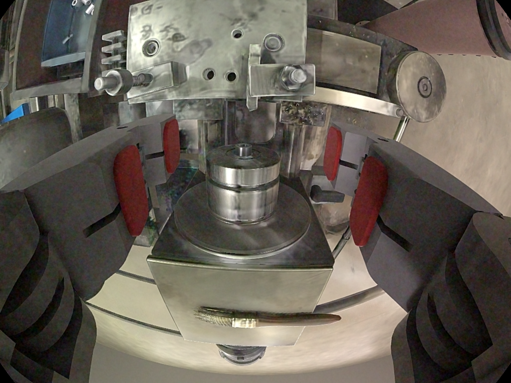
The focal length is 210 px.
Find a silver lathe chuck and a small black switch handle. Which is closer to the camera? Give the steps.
Silver lathe chuck: at (250, 189), depth ≈ 17.5 cm
Small black switch handle: at (315, 195), depth ≈ 48.6 cm
Depths: 17.5 < 48.6
Closer: silver lathe chuck
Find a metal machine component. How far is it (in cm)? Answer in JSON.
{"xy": [183, 45], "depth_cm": 15.9}
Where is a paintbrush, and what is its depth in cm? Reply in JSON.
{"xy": [211, 315], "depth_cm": 17.7}
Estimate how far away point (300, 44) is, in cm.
16.1
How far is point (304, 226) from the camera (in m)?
0.189
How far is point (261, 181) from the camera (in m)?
0.174
